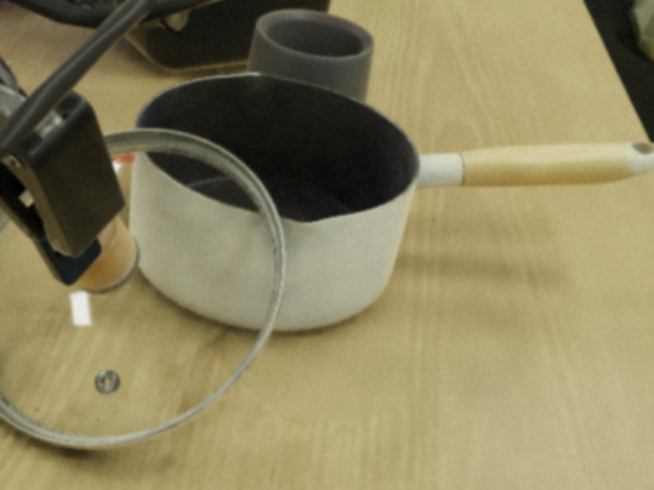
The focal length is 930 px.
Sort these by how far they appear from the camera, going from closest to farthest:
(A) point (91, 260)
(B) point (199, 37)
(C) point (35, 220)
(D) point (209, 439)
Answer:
(C) point (35, 220) → (A) point (91, 260) → (D) point (209, 439) → (B) point (199, 37)

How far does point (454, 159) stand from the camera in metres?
0.55

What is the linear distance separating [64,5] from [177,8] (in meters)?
0.03

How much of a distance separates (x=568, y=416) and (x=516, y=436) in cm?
3.8

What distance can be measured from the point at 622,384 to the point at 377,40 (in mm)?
467

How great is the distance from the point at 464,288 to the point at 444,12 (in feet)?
1.60

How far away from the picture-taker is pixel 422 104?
2.585ft

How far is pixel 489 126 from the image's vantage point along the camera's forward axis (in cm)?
77.5

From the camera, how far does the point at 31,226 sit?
318 millimetres

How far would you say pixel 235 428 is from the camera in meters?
0.45

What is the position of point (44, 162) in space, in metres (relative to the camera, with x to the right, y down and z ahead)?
(-0.083, -0.024, 0.269)

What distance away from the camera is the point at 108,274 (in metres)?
0.41

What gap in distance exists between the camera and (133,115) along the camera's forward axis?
68.6 centimetres

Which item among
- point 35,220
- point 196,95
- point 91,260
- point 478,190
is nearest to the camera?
point 35,220

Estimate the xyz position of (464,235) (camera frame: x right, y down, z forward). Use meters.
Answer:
(0.093, -0.006, 0.629)

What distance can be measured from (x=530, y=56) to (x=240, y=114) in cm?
42.1

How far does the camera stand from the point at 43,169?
26.9cm

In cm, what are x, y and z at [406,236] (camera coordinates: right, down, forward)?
(5.2, -0.5, 61.5)

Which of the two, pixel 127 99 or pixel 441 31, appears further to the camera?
pixel 441 31

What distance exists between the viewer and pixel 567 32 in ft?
3.26

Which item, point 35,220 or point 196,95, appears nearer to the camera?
point 35,220

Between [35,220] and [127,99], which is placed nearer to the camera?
[35,220]

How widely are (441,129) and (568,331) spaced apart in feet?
0.81
